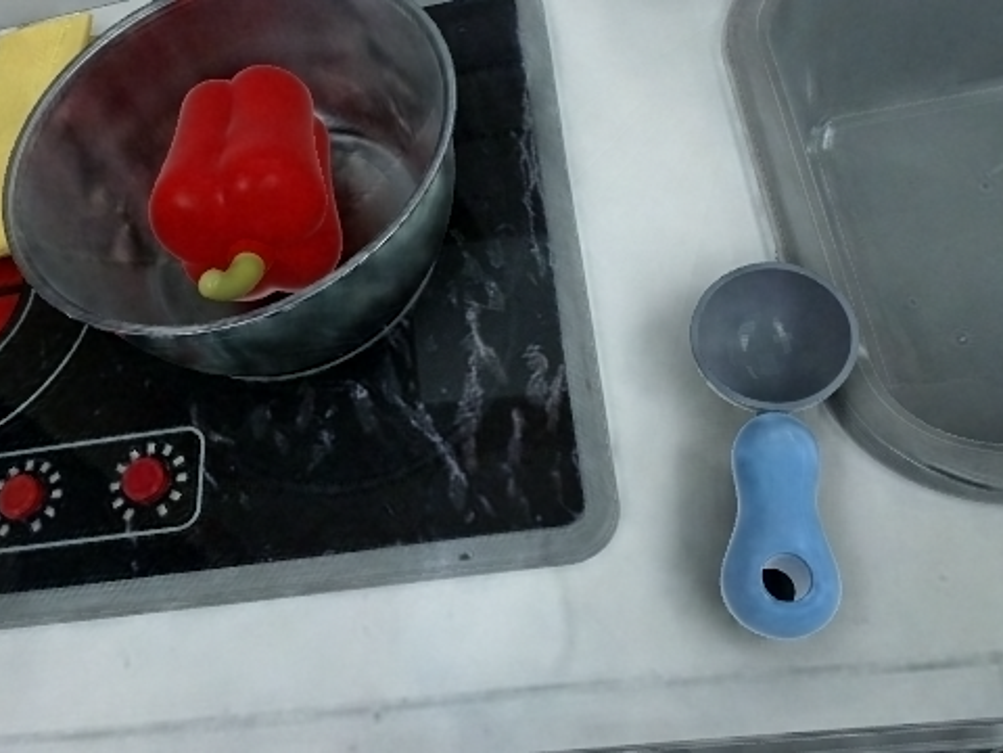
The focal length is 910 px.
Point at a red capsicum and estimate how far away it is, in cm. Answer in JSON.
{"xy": [245, 218], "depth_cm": 22.2}
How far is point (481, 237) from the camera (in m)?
0.25
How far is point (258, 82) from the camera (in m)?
0.24
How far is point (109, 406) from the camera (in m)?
0.25
